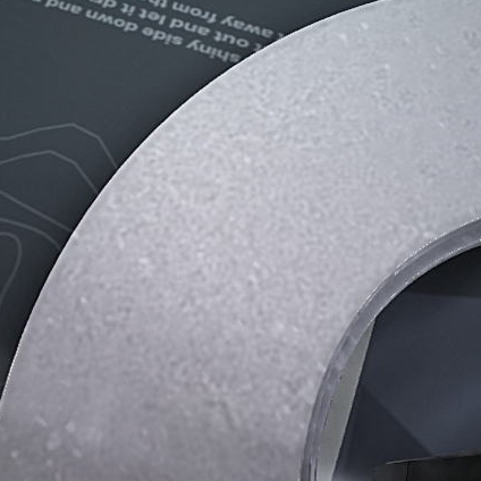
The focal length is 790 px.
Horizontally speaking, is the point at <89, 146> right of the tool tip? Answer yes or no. no
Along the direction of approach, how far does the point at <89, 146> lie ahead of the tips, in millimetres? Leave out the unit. 62
